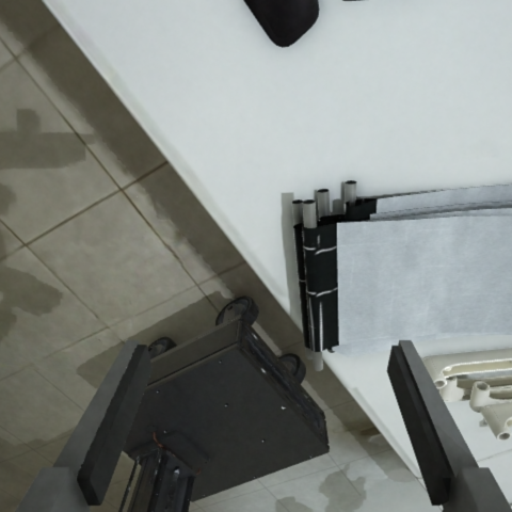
**Question:** Approach-axis distance from fingertips to the grey fabric panel at x=394, y=284, please.
[1] 18.1 cm
[2] 35.3 cm
**Answer:** [1]

**Question:** left or right of the gripper, the surface at x=506, y=306?
[1] left
[2] right
**Answer:** [2]

**Question:** Gripper-frame vertical error to the surface at x=308, y=68?
[1] down: 7.7 cm
[2] up: 7.7 cm
**Answer:** [2]

**Question:** Looking at the image, how far left or right of the fingertips is the surface at x=504, y=54?
[1] right: 16.4 cm
[2] left: 16.4 cm
**Answer:** [1]

**Question:** I'm the arm. In my wrist camera, how far is the surface at x=504, y=54 above or below where I'm pointing?
[1] up: 8.6 cm
[2] down: 8.6 cm
**Answer:** [1]

**Question:** Should the end effector go left or right so it's aligned with the grey fabric panel at x=394, y=284?
[1] left
[2] right
**Answer:** [2]

**Question:** Which side would I find the surface at x=308, y=68 on relative to my fingers, left or right?
[1] right
[2] left
**Answer:** [1]

